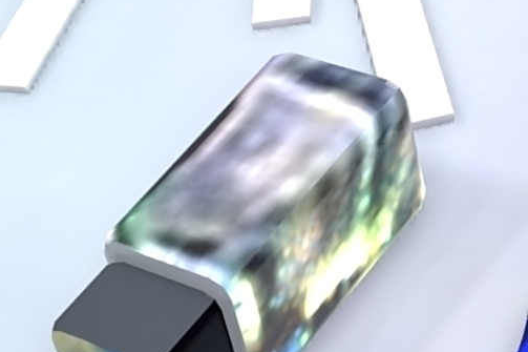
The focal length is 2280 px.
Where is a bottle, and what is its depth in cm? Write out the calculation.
Location: (343, 171)
Endpoints: (202, 131), (361, 279)
Size in the image = √((361 − 202)² + (279 − 131)²) = 217 px
Actual size ≈ 5.0 cm
Depth = focal length × actual size ÷ size in the image = 2280 × 5.0 ÷ 217 = 52.5 cm
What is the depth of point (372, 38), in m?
0.59
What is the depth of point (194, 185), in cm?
51.0
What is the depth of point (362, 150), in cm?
51.2
